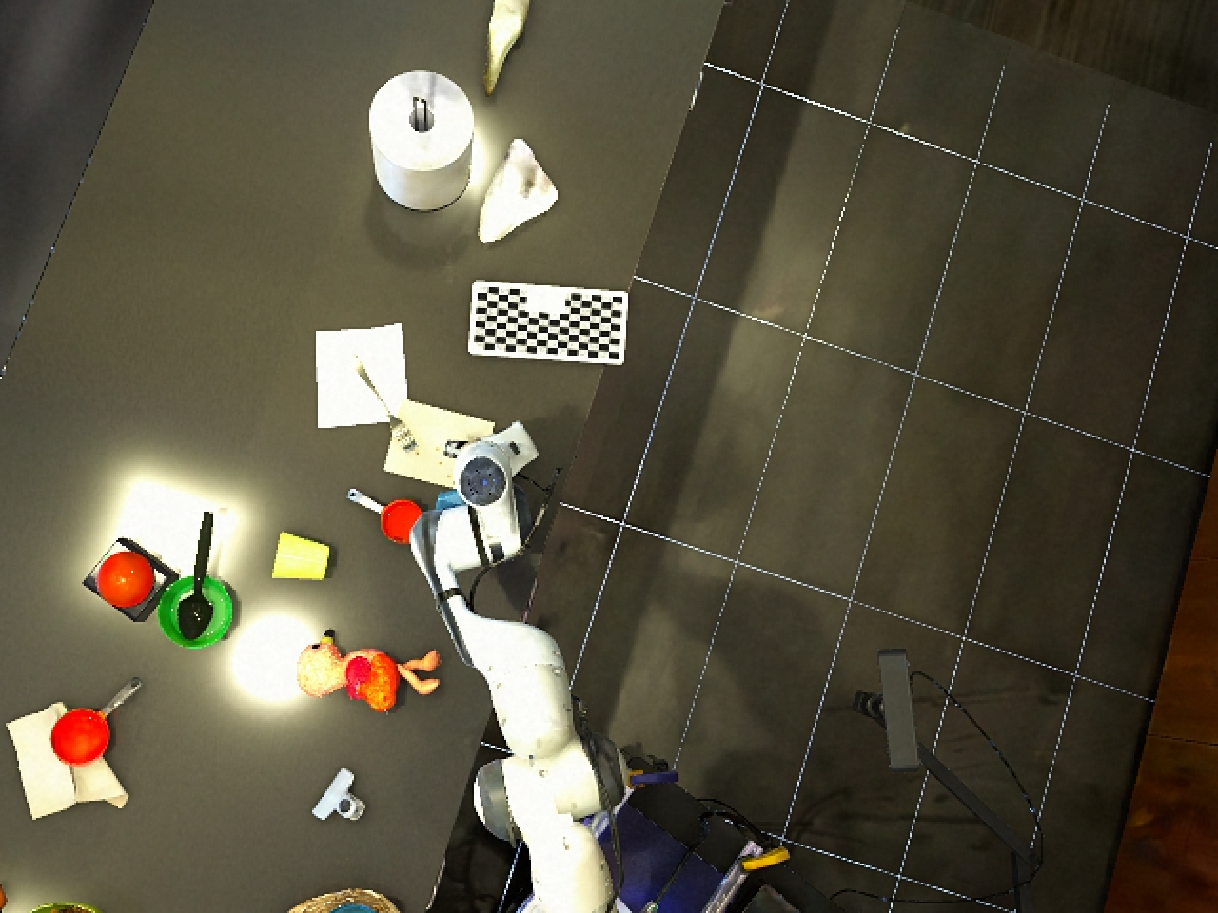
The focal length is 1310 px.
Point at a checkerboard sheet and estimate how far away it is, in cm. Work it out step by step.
Pixel: (562, 318)
Edge pixels: (470, 317), (625, 328)
Span in pixels = √((625 − 470)² + (328 − 317)²) = 155 px
Physical span ≈ 27.5 cm
Depth = focal length × physical span ÷ span in pixels = 1310 × 27.5 ÷ 155 = 232.4 cm
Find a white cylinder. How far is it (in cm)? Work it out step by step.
Pixel: (421, 158)
Edge pixels: (371, 140), (473, 140)
Span in pixels = 473 − 371 = 102 px
Physical span ≈ 16.4 cm
Depth = focal length × physical span ÷ span in pixels = 1310 × 16.4 ÷ 102 = 210.6 cm
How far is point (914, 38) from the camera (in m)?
3.482
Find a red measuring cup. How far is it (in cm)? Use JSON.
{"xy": [78, 740], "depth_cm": 213.0}
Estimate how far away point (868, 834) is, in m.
3.195
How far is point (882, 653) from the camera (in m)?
1.889
